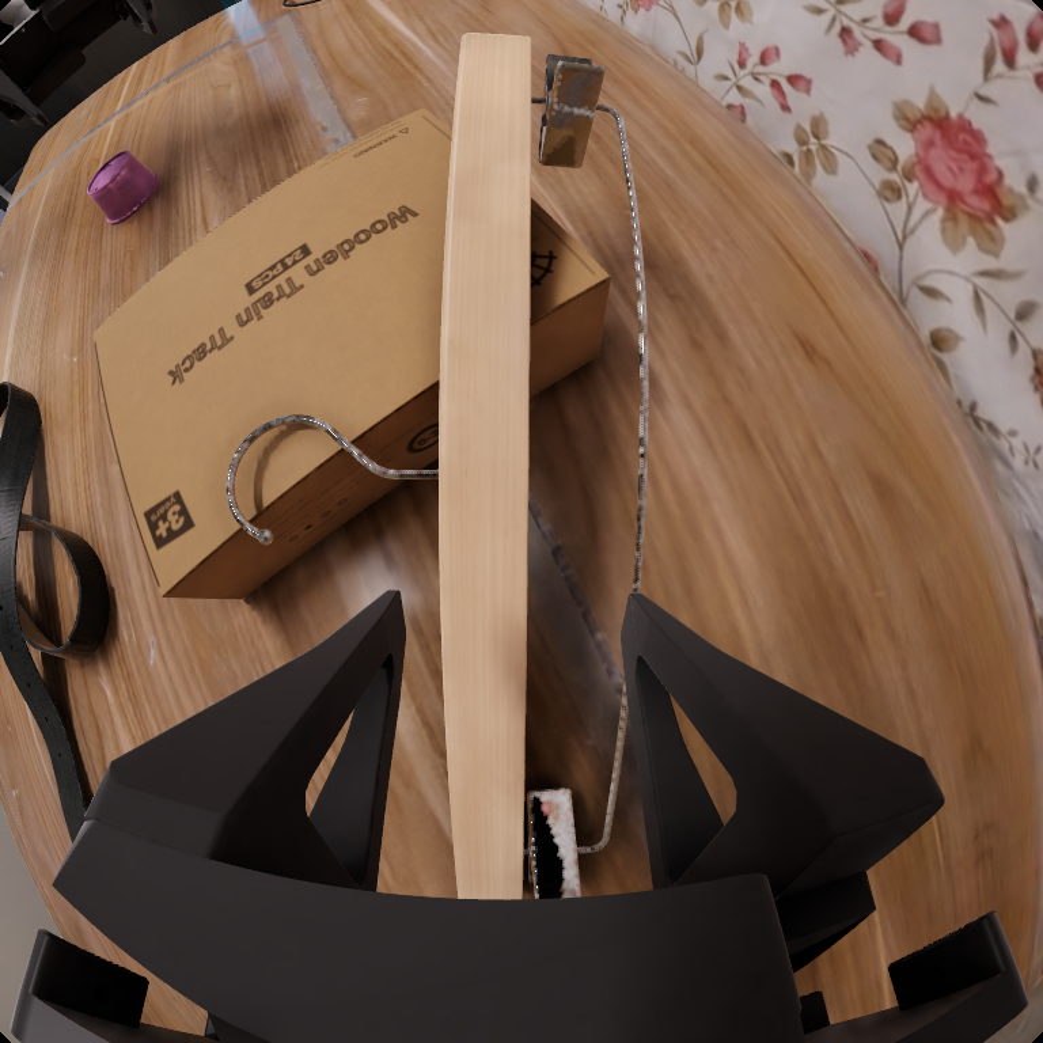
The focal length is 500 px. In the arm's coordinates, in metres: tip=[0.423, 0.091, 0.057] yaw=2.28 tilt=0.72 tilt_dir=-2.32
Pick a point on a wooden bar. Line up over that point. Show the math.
Wooden bar: at (482, 238)
Spot straight below the gripper: (523, 611)
Error right in the image ~ -0.013 m
Error up in the image ~ 0.114 m
Image right, in the arm's axes = (cos(yaw), sin(yaw)) = (cos(2.28), sin(2.28)) = (-0.651, 0.759)
Image up, in the arm's axes = (-sin(yaw), cos(yaw)) = (-0.759, -0.651)
Move = error right * image right + error up * image up = -0.013 * (-0.651, 0.759) + 0.114 * (-0.759, -0.651) = (-0.078, -0.084) m
Goal = tip + move = (0.423, 0.091) + (-0.078, -0.084) = (0.345, 0.007) m
Length of the move = sqrt((-0.078)**2 + (-0.084)**2) = 0.115 m
Lined up to begin with (within 0.02 m)? 0.115 >= 0.02, so no
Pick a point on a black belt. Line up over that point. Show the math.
Black belt: at (12, 636)
Spot straight below the gripper: (523, 611)
Error right in the image ~ -0.310 m
Error up in the image ~ -0.039 m
Image right, in the arm's axes = (cos(yaw), sin(yaw)) = (cos(2.28), sin(2.28)) = (-0.651, 0.759)
Image up, in the arm's axes = (-sin(yaw), cos(yaw)) = (-0.759, -0.651)
Move = error right * image right + error up * image up = -0.310 * (-0.651, 0.759) + (-0.039) * (-0.759, -0.651) = (0.231, -0.210) m
Goal = tip + move = (0.423, 0.091) + (0.231, -0.210) = (0.654, -0.119) m
Length of the move = sqrt(0.231**2 + (-0.210)**2) = 0.312 m
Lined up to begin with (within 0.02 m)? 0.312 >= 0.02, so no
